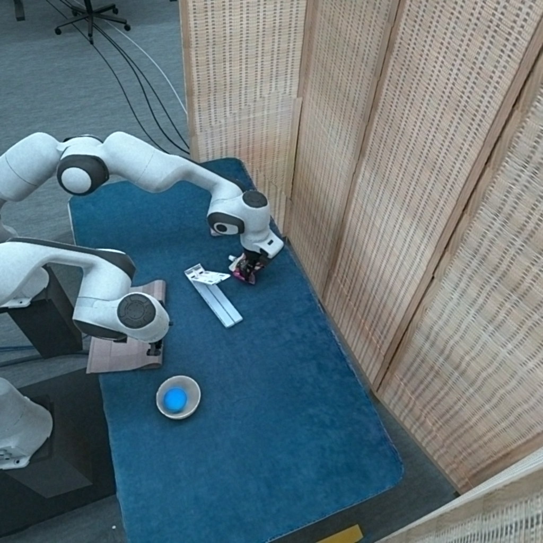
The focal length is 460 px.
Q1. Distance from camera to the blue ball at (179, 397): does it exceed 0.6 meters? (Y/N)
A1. Y

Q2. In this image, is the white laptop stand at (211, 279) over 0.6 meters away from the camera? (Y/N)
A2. Y

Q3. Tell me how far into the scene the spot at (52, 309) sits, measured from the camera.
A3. Roughly 1.52 meters

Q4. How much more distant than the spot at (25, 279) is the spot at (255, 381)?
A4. Roughly 0.53 meters

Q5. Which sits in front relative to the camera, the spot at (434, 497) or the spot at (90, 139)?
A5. The spot at (90, 139)

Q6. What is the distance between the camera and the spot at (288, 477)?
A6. Roughly 1.16 meters

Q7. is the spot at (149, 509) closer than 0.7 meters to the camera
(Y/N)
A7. N

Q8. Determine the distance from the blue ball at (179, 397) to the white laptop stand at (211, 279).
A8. Roughly 0.36 meters

